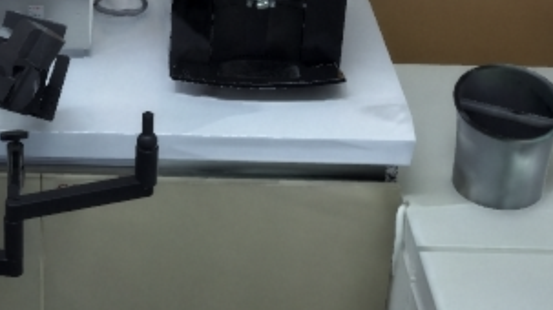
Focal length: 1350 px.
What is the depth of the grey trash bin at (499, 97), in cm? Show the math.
True size ≈ 23.7 cm
Opposite edges: (507, 209), (510, 64)
Apparent size = √((510 − 507)² + (209 − 64)²) = 145 px
Depth = focal length × true size / apparent size = 1350 × 23.7 / 145 = 220.7 cm
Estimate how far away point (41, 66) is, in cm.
187.9
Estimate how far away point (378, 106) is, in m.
2.17
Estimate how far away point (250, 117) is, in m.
2.13
